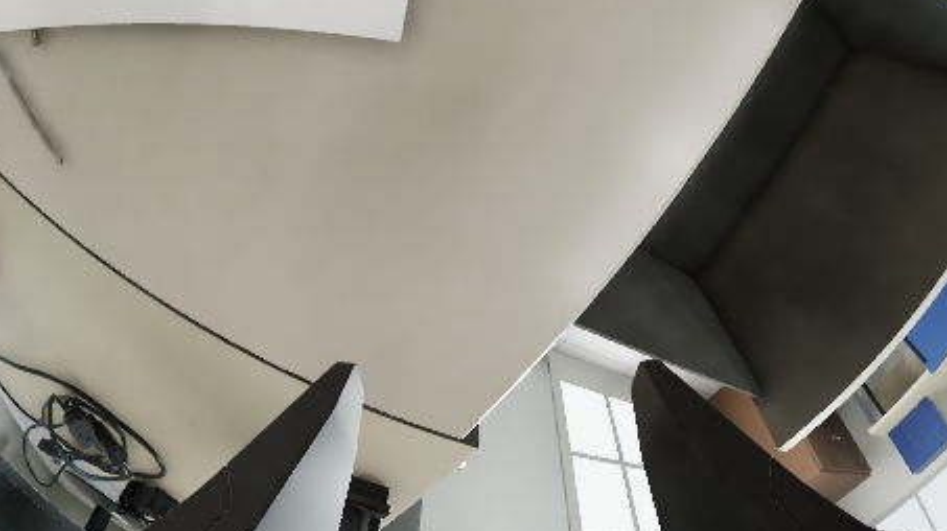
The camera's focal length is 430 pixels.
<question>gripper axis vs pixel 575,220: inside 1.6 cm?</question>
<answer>nope</answer>
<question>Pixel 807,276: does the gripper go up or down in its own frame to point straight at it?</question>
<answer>down</answer>
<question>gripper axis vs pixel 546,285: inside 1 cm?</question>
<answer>nope</answer>
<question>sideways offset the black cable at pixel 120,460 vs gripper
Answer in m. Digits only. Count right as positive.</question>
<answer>-0.29</answer>
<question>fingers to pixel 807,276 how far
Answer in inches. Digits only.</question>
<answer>18</answer>
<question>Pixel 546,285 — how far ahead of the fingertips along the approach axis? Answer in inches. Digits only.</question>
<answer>3</answer>
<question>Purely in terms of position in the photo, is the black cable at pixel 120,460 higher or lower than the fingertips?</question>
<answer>lower</answer>
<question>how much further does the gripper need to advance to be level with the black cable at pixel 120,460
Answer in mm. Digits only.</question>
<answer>44</answer>
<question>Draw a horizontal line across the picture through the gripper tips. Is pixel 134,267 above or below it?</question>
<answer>above</answer>
